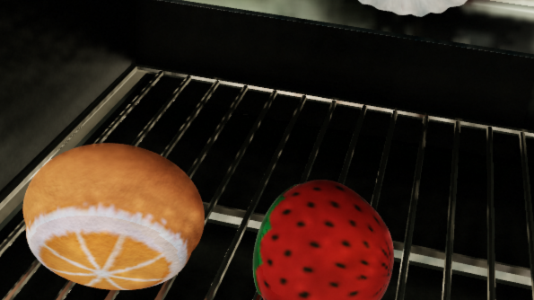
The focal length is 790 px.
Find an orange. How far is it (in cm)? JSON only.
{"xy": [136, 208], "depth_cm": 23.0}
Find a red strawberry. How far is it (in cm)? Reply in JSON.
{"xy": [300, 242], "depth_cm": 23.4}
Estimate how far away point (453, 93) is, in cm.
39.9
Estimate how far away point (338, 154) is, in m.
0.405
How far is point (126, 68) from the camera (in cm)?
42.2
